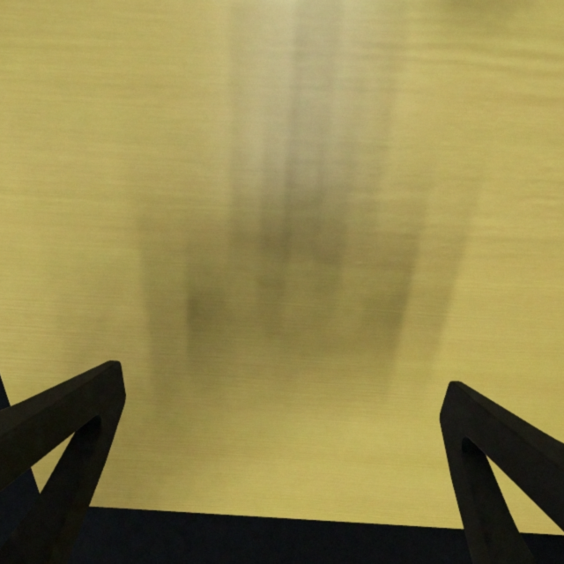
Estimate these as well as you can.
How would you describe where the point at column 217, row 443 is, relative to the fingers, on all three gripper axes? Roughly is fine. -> 5 cm left, 15 cm down and 11 cm forward to reach the point at column 217, row 443.
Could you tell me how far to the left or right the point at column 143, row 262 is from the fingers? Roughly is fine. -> I'd say 8 cm left.
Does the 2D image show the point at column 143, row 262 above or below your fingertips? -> The point at column 143, row 262 appears above the fingertips in the 2D image.
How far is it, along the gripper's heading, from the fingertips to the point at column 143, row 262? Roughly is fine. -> About 12 cm, forward only.
